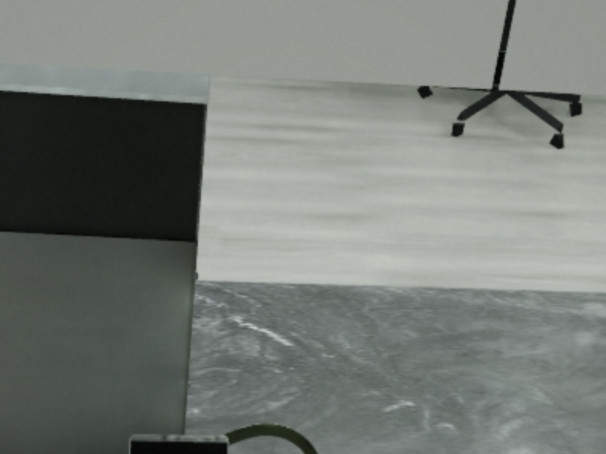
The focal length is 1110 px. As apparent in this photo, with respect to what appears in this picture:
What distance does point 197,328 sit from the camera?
4.209 ft

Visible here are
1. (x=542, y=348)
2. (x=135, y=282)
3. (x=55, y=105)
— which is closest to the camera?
(x=55, y=105)

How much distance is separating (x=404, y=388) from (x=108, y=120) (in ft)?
1.980

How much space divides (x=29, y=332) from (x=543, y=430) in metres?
0.612

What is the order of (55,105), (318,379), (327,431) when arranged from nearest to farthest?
1. (55,105)
2. (327,431)
3. (318,379)

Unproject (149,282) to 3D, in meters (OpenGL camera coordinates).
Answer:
(-0.108, -0.039, -0.781)

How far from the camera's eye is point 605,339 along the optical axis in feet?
4.436

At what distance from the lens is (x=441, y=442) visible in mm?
1147

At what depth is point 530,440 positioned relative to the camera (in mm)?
1164

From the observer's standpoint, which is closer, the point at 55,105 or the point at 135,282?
the point at 55,105

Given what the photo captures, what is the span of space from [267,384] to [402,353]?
0.569 ft

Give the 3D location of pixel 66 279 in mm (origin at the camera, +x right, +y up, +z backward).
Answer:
(-165, -37, -775)

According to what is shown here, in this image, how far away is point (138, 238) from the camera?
76.5 centimetres

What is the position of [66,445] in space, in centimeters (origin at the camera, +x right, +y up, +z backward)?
(-17.9, -16.6, -84.2)

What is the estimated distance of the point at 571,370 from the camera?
1.287 m

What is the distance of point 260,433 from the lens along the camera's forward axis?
76.8 centimetres

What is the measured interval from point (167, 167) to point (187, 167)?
0.013 m

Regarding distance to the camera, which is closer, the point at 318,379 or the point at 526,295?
the point at 318,379

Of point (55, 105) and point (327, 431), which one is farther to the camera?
point (327, 431)

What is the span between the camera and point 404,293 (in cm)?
139.9

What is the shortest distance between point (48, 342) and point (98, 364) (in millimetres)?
40

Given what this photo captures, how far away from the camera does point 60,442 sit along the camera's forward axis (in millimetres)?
840

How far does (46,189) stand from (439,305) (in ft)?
2.403
